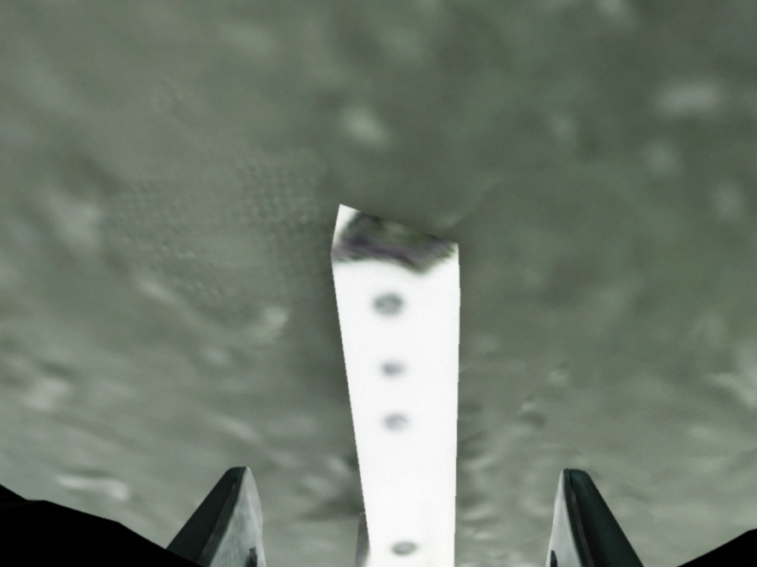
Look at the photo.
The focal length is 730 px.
> Would the gripper still be short of the surface at <399, 417> after advancing 2 cm in the direction it points? Write 1 for yes and 0 for no.
0
> Would the gripper still be short of the surface at <356, 382> after advancing 1.9 cm in the direction it points? Write 1 for yes and 0 for no.
0
> distance from camera to the narrow white bracket, in cm?
11.7 cm.
> Side offset from my fingertips to the surface at <390, 419>, in cm?
0.2 cm left.
